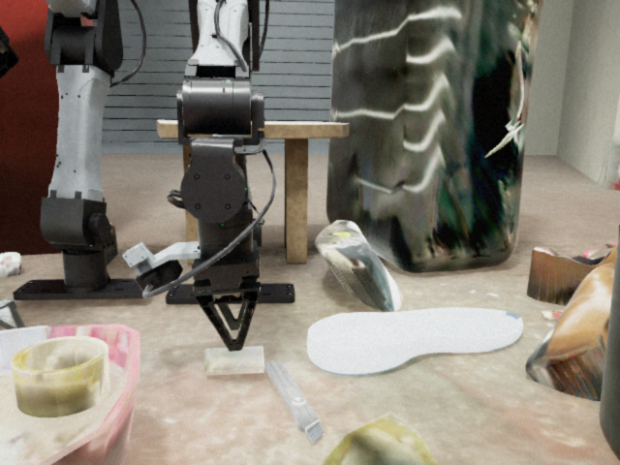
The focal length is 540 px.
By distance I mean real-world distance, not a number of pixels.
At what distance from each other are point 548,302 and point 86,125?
75.7cm

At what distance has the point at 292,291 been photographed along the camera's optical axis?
0.863 m

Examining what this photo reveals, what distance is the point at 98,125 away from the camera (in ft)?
2.653

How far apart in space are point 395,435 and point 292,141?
64.3cm

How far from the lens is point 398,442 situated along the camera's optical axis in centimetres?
45.5

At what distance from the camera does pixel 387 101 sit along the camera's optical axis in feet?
3.196

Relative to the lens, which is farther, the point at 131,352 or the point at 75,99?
the point at 75,99

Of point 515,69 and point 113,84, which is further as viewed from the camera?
point 515,69

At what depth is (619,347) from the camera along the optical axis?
0.475 m

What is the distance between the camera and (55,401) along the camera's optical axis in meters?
0.390

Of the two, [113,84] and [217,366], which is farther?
[113,84]

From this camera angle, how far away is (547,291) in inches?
33.71

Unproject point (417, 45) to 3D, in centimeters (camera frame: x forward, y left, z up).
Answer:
(88.5, -17.6, 30.8)

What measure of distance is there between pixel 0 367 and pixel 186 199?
21.3 cm

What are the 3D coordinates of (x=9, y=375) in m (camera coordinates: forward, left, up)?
(0.454, 0.254, -0.120)

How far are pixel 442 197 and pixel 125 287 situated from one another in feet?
1.791

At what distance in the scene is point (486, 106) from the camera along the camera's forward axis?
3.021 ft
